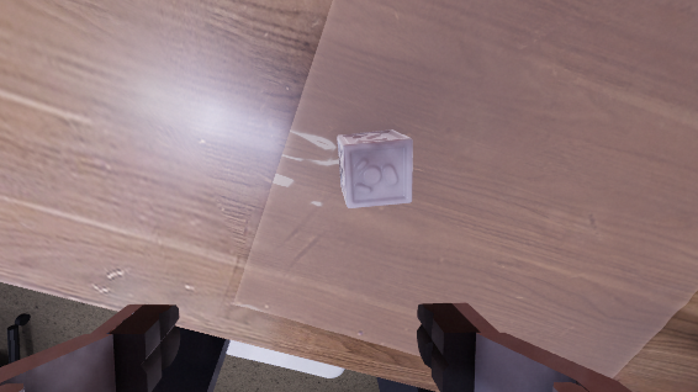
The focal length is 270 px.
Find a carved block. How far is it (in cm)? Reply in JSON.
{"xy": [373, 160], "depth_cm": 20.3}
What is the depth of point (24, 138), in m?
0.253
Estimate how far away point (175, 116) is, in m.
0.246
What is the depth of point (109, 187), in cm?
26.7
